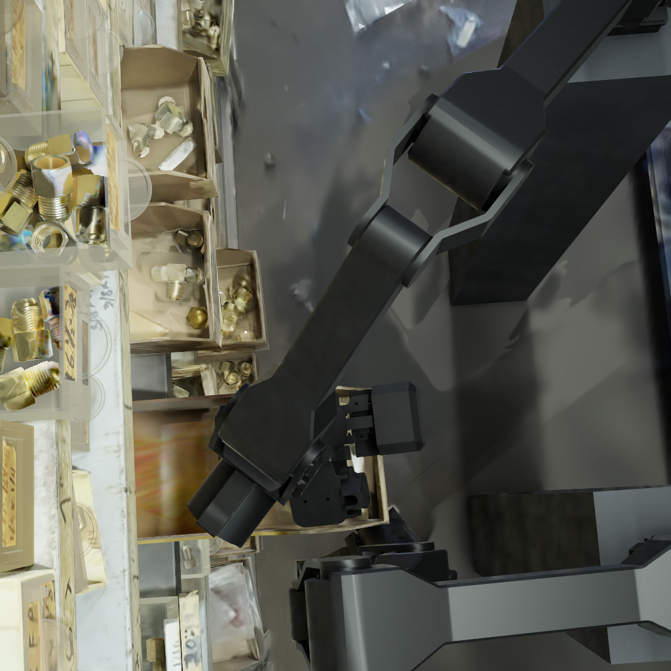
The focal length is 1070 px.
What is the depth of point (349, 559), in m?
0.707
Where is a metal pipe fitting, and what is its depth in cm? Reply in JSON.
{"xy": [54, 182], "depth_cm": 62.1}
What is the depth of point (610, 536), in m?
0.894
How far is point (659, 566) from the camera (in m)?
0.742
